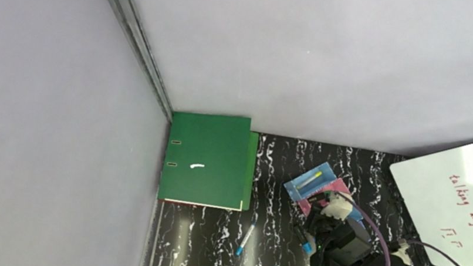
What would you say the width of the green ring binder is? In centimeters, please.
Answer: 33.8 cm
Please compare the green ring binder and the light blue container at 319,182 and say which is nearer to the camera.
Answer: The green ring binder
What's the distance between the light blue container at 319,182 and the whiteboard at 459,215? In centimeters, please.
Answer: 47.5 cm
